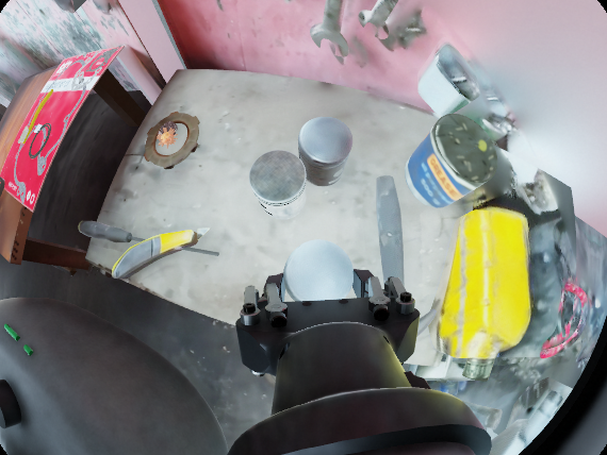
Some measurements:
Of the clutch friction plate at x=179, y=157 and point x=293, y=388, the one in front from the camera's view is point x=293, y=388.
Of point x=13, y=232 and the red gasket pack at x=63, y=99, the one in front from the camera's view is point x=13, y=232.
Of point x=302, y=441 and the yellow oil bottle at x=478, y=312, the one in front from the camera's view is point x=302, y=441.
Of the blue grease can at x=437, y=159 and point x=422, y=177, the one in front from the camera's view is the blue grease can at x=437, y=159.
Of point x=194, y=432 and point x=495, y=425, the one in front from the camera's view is point x=495, y=425.
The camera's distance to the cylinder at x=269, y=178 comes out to 0.239 m.
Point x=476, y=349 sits 0.232 m from the camera.
